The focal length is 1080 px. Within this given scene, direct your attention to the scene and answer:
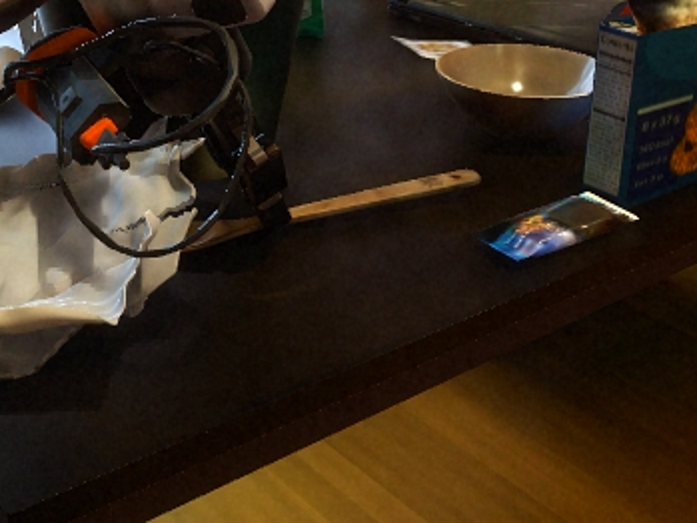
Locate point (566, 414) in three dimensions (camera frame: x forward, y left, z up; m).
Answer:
(1.913, -0.385, -0.270)

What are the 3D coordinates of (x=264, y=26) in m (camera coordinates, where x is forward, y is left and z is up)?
(0.832, 0.064, 0.181)

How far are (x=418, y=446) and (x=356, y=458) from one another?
11.0 centimetres

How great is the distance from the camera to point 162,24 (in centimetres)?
63.2

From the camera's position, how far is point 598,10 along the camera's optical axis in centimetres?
133.8

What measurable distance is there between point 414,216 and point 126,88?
0.241 meters

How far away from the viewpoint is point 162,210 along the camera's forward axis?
664 mm

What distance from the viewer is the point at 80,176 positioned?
2.339 feet

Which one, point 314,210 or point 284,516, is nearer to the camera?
point 314,210

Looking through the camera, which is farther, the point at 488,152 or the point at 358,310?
the point at 488,152

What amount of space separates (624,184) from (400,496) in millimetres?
972

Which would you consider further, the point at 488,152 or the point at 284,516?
the point at 284,516

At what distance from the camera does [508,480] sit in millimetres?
1748

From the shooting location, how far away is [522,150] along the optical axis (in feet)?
3.191

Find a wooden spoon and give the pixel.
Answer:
[446, 184]

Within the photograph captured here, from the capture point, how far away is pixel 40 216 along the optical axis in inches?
27.52

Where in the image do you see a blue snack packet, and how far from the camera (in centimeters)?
(584, 214), 81.0 centimeters

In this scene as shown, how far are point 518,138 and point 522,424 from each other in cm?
99.5

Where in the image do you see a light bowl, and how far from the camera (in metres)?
(496, 74), 1.058 metres

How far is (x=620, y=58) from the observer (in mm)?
805
